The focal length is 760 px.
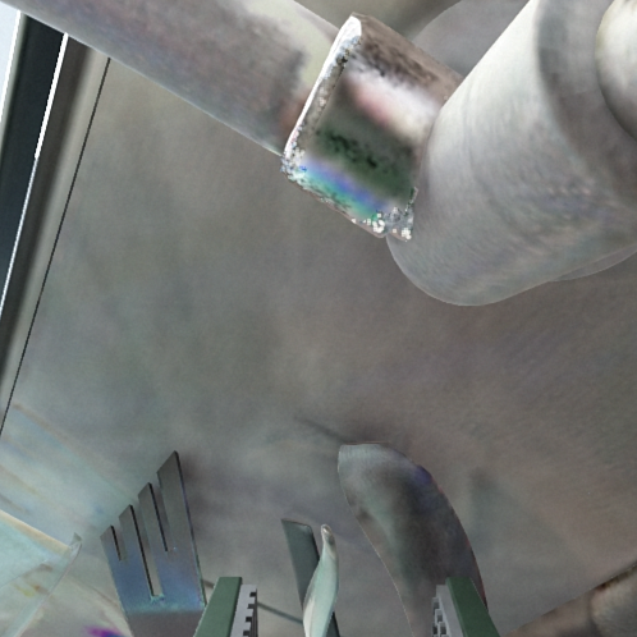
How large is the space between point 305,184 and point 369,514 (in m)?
0.123

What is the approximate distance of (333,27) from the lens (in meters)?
0.108

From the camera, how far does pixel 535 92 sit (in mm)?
71

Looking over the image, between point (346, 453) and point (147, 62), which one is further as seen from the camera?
point (346, 453)

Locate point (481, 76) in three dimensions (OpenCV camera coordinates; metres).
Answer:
(0.018, -0.026, 0.083)

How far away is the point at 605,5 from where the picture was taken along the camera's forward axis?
72 millimetres

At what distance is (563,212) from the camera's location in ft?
0.255

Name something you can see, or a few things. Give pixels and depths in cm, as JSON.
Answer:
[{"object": "slotted spatula", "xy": [154, 631], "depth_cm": 25.7}, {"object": "white tap", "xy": [523, 168], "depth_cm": 7.7}]

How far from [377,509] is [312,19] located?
13.6 cm

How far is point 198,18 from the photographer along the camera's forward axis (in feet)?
0.329

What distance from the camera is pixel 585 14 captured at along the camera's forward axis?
0.235ft

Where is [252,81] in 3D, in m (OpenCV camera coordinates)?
(-0.009, -0.032, 0.103)

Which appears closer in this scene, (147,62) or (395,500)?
(147,62)

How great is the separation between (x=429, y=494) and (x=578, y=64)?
136 mm

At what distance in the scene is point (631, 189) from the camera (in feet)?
0.231

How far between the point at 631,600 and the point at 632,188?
0.192 metres

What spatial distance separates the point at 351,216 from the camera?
0.110 meters

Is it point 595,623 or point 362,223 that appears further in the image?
point 595,623
